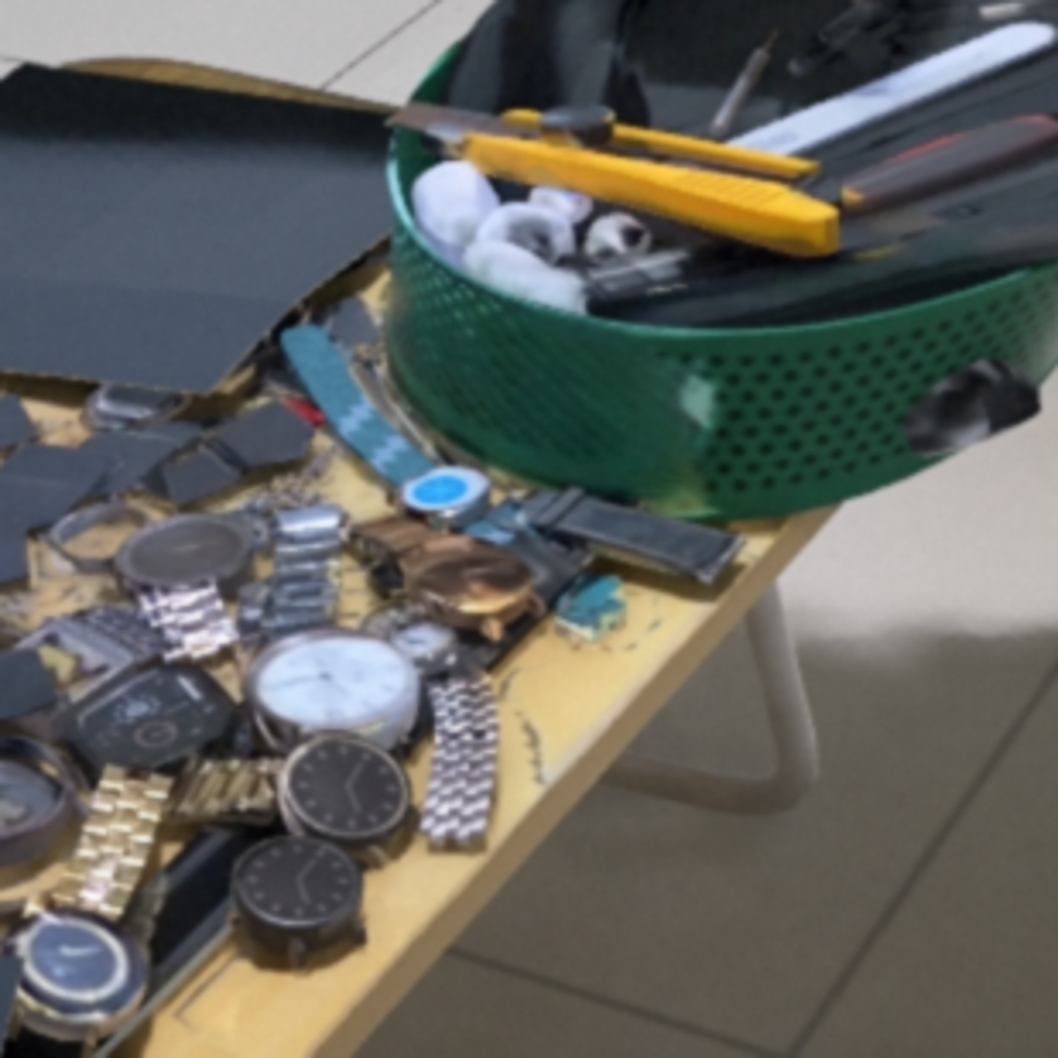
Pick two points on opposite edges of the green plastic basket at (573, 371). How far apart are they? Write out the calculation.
Real size ~ 21.1 cm
Edge pixels: (387, 295), (1040, 413)
Size in pixels = sqrt((1040 - 387)**2 + (413 - 295)**2) = 664 px
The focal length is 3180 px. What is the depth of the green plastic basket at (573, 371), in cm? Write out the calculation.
Distance from the camera = focal length * real size / size in pixels = 3180 * 21.1 / 664 = 101.1 cm
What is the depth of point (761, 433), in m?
0.95
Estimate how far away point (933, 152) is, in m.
1.02
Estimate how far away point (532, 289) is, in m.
0.98
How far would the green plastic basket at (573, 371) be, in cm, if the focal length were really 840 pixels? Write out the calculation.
Distance from the camera = focal length * real size / size in pixels = 840 * 21.1 / 664 = 26.7 cm
